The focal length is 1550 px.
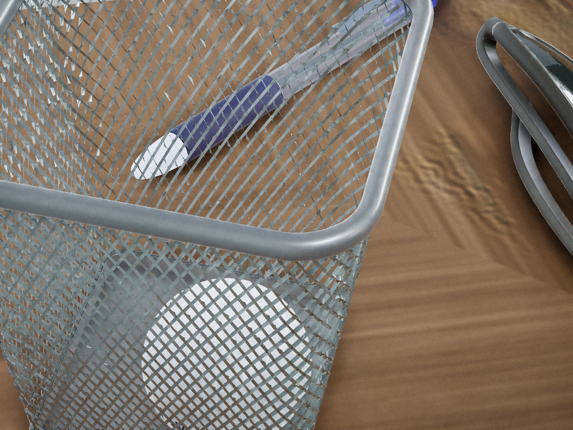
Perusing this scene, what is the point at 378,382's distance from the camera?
419mm

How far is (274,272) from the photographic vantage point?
1.025ft

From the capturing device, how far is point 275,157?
48.0cm

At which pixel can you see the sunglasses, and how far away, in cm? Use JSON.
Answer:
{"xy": [540, 66], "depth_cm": 46.3}

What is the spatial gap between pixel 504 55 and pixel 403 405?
15.3 centimetres

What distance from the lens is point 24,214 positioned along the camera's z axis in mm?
317

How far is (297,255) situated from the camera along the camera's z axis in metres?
0.302

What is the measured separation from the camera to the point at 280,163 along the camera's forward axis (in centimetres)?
47.8

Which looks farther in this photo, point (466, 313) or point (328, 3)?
point (466, 313)

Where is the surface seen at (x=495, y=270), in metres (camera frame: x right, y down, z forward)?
(0.061, 0.016, 0.449)

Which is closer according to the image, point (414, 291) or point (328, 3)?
point (328, 3)

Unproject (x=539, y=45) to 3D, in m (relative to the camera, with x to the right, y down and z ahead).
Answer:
(0.080, -0.053, 0.488)

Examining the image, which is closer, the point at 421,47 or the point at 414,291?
the point at 421,47

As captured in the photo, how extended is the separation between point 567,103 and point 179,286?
0.126 m

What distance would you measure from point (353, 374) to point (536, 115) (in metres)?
0.109

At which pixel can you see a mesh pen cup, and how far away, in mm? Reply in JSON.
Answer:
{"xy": [103, 369], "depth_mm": 416}

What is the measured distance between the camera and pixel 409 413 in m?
0.412

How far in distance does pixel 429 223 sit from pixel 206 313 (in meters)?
0.109

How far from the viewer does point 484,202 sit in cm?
46.9
